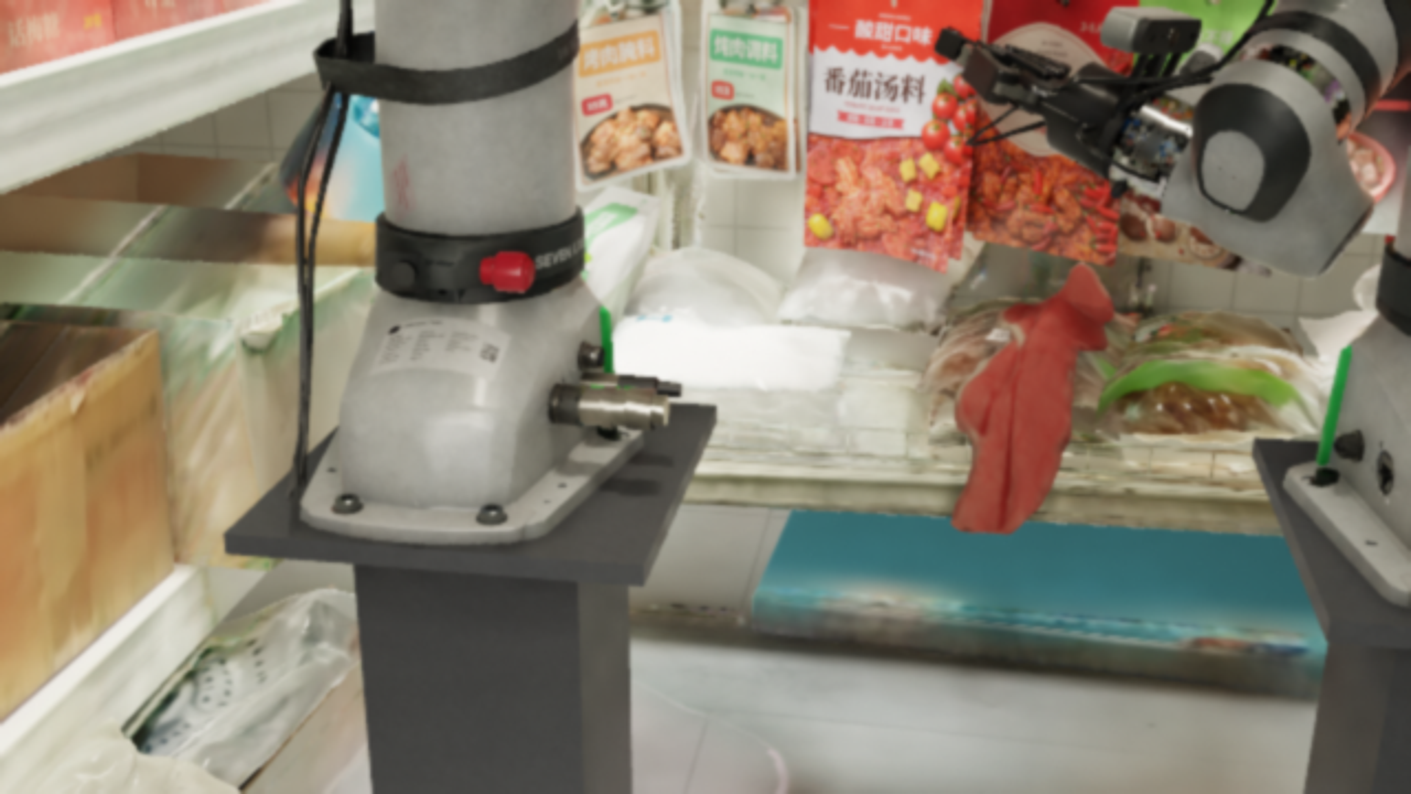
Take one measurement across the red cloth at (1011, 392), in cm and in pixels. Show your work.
True size ~ 8.9 cm
Endpoints: (970, 376), (1071, 416)
Size in the image = sqrt((1071 - 970)**2 + (416 - 376)**2) = 109 px
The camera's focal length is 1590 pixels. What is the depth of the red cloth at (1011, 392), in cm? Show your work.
Distance from the camera = focal length * true size / size in the image = 1590 * 8.9 / 109 = 129.8 cm
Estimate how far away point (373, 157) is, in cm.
132.1
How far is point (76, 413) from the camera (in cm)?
99.6
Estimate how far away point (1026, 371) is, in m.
1.291
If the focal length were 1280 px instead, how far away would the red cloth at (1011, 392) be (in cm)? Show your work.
Distance from the camera = focal length * true size / size in the image = 1280 * 8.9 / 109 = 104.5 cm
